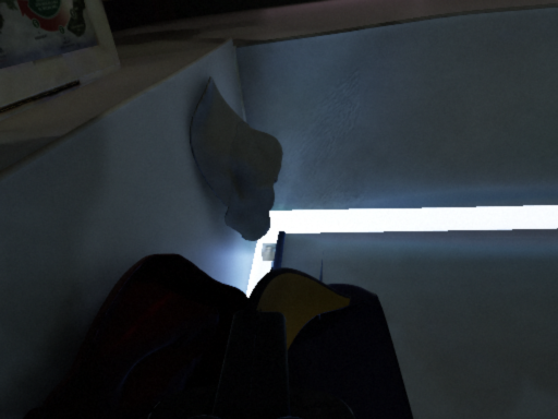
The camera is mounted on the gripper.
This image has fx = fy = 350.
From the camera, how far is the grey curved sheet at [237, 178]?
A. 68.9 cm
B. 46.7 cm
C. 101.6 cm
B.
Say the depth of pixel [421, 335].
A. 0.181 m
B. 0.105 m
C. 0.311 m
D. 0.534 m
D.
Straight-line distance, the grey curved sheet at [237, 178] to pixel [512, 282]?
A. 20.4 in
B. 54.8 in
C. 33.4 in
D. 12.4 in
A.
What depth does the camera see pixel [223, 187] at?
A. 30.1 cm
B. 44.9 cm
B.
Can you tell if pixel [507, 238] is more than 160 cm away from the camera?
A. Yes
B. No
B.
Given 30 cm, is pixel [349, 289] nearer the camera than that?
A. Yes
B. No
A.
